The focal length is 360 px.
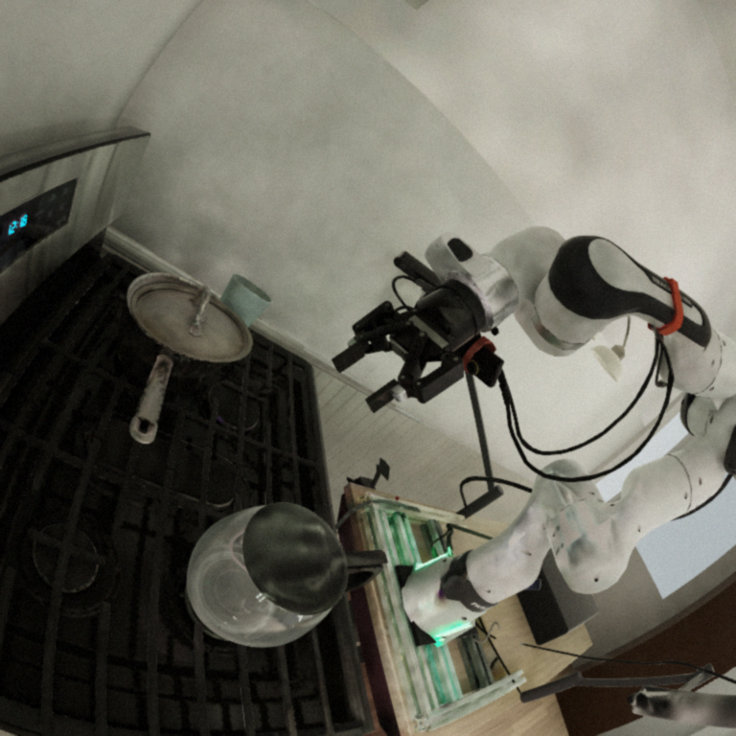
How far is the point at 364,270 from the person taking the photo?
819mm

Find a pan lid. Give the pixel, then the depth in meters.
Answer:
[177,310], 0.456 meters

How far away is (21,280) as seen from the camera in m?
0.264

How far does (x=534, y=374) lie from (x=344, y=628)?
3.312ft

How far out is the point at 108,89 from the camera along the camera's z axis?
14.59 inches

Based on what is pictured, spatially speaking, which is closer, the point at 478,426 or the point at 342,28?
the point at 342,28

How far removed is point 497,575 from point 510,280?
44.6 centimetres

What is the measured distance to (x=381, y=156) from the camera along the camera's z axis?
25.97 inches

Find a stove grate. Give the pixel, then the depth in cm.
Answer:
(344, 632), 40.0 cm

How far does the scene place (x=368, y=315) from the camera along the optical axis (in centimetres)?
44.3

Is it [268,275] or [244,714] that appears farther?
[268,275]

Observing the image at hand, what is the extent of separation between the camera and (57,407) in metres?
0.371

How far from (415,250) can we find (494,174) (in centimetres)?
26.3

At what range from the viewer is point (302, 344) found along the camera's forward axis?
3.001 ft

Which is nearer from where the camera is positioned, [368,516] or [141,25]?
[141,25]

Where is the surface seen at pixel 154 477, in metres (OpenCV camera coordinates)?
(-0.283, 0.146, 0.411)

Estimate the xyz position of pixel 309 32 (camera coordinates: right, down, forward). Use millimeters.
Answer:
(-110, -628, 470)

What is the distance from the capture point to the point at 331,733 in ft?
0.875

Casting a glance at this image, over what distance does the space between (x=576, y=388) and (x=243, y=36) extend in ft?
4.879
